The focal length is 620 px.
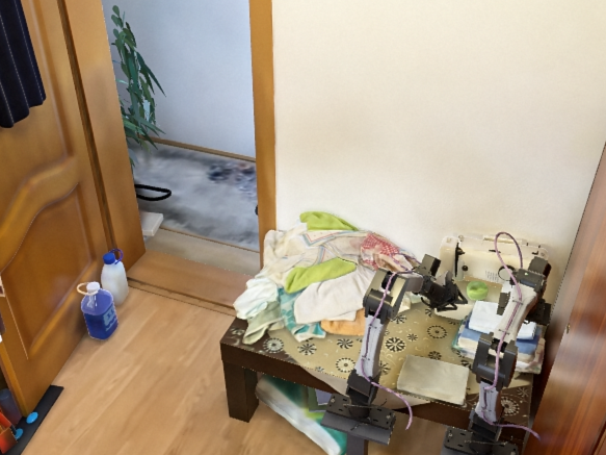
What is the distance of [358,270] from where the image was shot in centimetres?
230.4

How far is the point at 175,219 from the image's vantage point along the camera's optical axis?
353.8 centimetres

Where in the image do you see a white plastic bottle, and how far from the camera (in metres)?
[112, 267], 2.869 metres

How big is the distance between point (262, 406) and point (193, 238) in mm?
1191

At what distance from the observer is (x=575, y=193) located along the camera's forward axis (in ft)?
6.545

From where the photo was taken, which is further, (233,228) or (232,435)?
(233,228)

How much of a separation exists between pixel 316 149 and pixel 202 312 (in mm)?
1096

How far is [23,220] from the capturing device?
223.2 centimetres

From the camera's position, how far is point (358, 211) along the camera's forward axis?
92.95 inches

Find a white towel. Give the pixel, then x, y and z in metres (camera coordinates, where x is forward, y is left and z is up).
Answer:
(344, 301), at (2.225, -0.148, -0.262)

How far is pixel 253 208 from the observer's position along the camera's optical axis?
362.3 centimetres

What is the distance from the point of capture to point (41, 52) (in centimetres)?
219.6

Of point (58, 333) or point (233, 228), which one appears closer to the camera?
point (58, 333)

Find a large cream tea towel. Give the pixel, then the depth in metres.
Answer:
(287, 245), 2.306 metres

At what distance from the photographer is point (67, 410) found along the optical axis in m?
2.497

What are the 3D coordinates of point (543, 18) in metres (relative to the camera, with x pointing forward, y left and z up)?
(1.730, -0.674, 0.587)

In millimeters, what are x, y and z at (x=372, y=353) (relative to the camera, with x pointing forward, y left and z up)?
(1792, -200, -360)

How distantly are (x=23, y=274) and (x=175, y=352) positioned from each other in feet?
2.465

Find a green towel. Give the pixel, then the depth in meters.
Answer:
(295, 283), 2.219 meters

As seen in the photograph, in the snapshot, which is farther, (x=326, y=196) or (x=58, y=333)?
(x=58, y=333)

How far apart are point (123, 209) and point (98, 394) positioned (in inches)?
34.25
